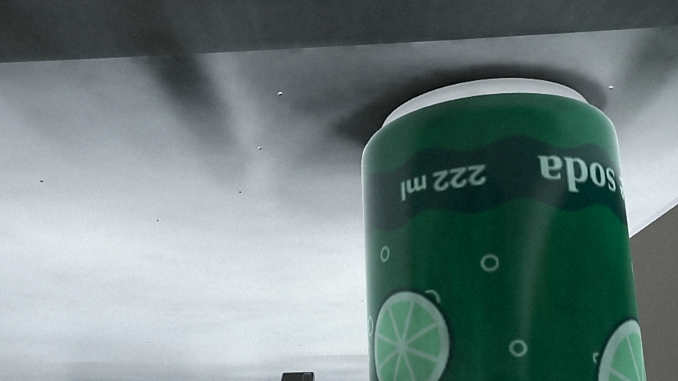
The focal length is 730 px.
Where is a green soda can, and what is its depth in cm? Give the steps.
Location: (475, 342)
Opposite edges: (366, 316), (637, 307)
Apparent size = √((637 − 366)² + (316 − 307)²) = 271 px
Physical size ≈ 5.4 cm
Distance from the camera = focal length × physical size ÷ apparent size = 730 × 5.4 ÷ 271 = 14.5 cm
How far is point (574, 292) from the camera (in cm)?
13.7
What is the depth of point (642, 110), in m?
0.17
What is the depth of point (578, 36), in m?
0.14
